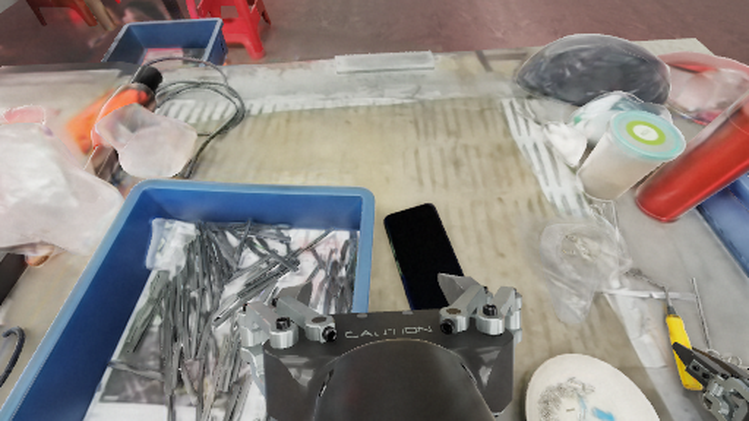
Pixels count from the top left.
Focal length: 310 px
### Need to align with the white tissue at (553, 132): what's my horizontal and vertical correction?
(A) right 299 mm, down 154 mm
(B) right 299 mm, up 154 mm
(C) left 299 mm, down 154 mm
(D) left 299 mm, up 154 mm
B

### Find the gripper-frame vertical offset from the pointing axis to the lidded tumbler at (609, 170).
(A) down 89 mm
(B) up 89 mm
B

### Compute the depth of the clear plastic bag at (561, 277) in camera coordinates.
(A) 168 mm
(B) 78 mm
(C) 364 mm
C

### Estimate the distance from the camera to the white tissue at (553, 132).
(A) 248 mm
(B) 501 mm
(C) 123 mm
B

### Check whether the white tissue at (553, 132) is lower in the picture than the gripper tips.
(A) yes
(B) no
B

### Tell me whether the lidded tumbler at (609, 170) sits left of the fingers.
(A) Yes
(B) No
B

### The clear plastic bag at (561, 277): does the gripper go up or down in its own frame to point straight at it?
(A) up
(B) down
B

